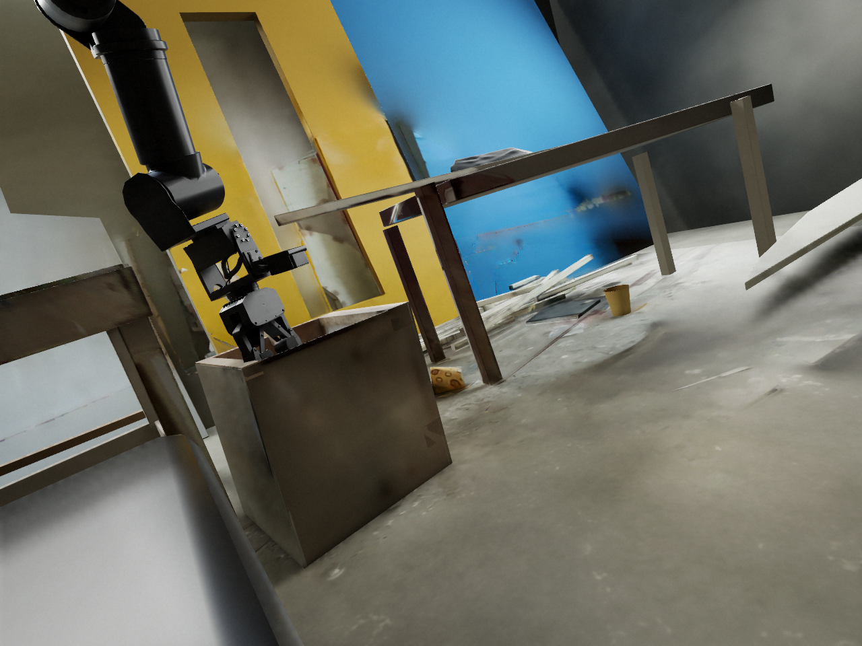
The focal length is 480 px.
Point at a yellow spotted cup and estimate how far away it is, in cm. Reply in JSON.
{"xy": [442, 377], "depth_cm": 127.9}
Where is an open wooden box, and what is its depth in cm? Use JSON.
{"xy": [300, 469], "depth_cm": 71.9}
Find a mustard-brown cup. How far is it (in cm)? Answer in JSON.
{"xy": [621, 300], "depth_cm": 152.1}
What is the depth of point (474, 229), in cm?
231.6
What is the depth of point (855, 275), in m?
1.257
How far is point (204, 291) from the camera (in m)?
1.595
